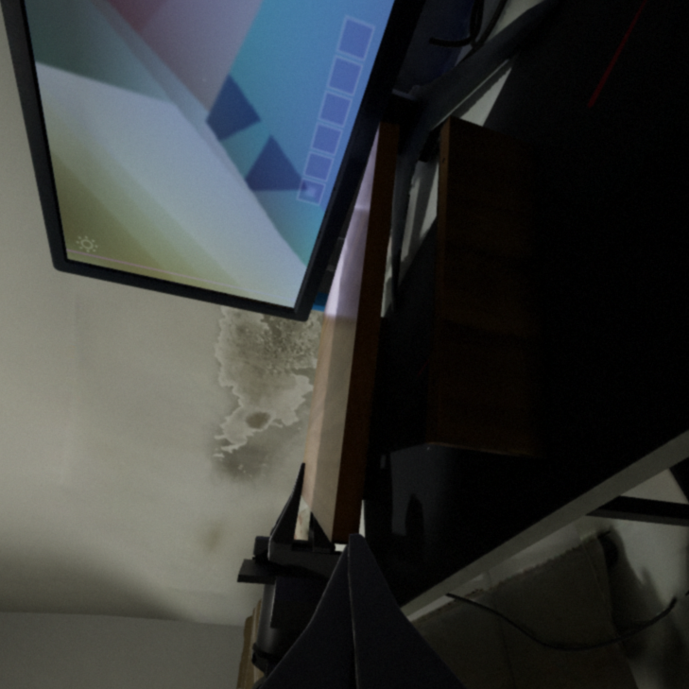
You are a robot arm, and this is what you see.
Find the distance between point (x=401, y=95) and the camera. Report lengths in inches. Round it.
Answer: Approx. 18 in
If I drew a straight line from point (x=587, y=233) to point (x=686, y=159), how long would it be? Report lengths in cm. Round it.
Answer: Approx. 5 cm
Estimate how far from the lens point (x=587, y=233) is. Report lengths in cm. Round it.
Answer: Approx. 23 cm
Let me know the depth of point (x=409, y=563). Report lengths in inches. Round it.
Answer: Approx. 14 in
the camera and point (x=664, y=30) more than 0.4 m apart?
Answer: No
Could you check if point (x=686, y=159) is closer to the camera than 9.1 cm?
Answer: No
